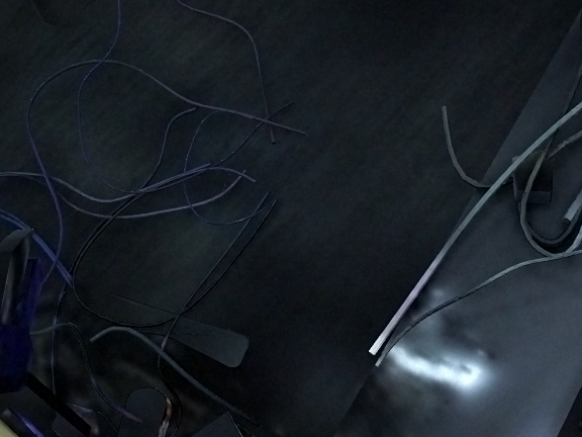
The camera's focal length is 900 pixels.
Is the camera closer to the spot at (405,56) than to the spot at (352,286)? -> No
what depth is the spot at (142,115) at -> 1.76 m
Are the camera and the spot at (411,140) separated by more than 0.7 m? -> Yes
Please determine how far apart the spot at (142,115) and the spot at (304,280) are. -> 0.50 m
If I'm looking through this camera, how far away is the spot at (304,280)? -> 1.53 m
